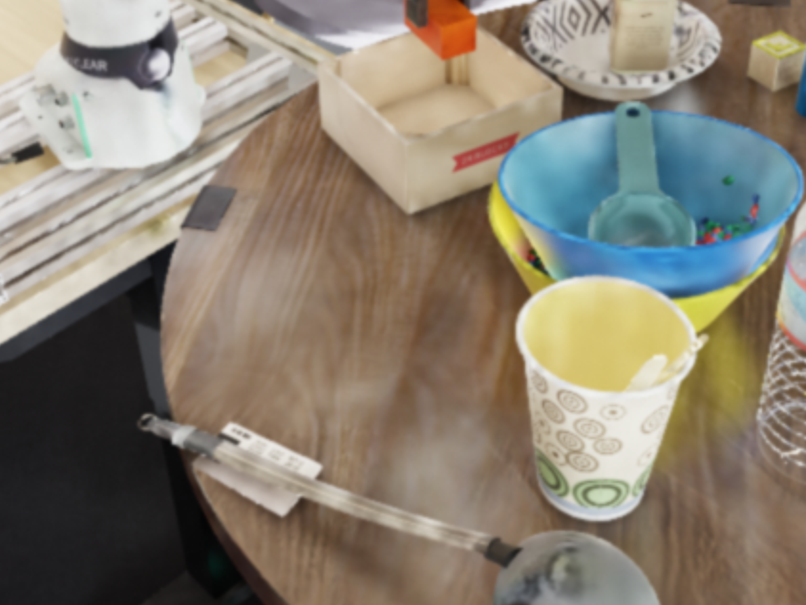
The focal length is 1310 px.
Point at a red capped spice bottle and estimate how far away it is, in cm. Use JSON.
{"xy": [629, 42], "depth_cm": 103.2}
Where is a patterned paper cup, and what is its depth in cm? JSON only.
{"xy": [587, 350], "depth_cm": 72.4}
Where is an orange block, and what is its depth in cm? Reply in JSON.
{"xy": [453, 39], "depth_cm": 94.4}
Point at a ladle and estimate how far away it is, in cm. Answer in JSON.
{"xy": [260, 462], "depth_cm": 74.7}
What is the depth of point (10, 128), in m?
1.489
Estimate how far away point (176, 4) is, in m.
1.675
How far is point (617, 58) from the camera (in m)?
1.043
